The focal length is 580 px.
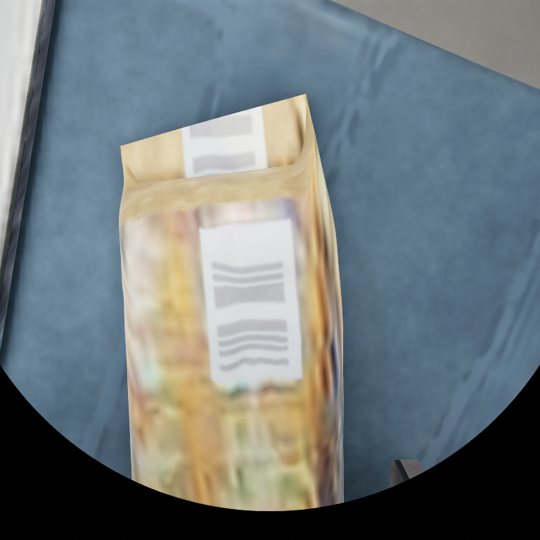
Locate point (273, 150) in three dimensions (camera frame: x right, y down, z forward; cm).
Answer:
(0.1, -3.6, 17.5)

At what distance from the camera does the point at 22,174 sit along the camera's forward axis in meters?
0.175

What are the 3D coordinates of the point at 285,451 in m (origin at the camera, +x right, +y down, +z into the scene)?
(0.004, 0.047, 0.151)

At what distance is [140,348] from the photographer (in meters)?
0.150

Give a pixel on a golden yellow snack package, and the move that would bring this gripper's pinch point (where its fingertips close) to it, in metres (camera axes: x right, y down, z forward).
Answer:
(260, 185), offset (0.007, -0.083, -0.012)

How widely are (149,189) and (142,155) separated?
21 mm

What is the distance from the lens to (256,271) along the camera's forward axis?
0.478 ft

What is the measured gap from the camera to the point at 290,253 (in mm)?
146

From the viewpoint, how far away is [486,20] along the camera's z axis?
0.888 m

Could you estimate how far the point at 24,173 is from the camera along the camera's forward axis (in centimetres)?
17.7

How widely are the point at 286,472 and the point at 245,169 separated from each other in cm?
8.7

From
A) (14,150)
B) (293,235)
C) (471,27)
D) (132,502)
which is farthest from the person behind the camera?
(471,27)

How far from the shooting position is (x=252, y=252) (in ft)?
0.477

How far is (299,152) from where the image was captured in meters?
0.173

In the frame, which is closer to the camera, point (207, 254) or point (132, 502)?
point (132, 502)

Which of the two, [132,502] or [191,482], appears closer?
[132,502]

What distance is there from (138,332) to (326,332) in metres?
0.049
